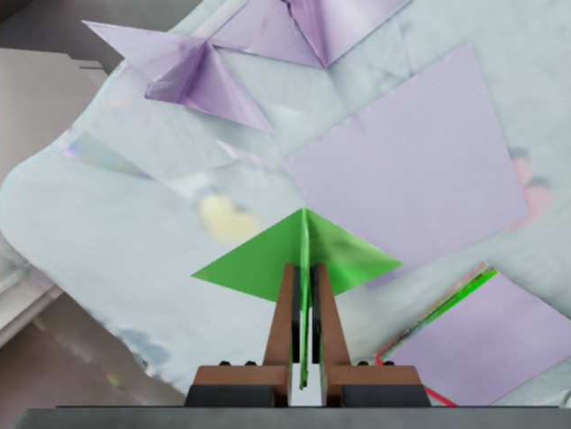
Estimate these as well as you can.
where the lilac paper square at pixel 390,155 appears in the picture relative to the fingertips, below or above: above
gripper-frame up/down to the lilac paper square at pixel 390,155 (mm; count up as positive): 41
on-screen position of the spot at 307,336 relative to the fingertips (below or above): below
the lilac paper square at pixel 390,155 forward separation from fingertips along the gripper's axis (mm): 101
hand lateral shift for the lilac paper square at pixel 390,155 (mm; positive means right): 65
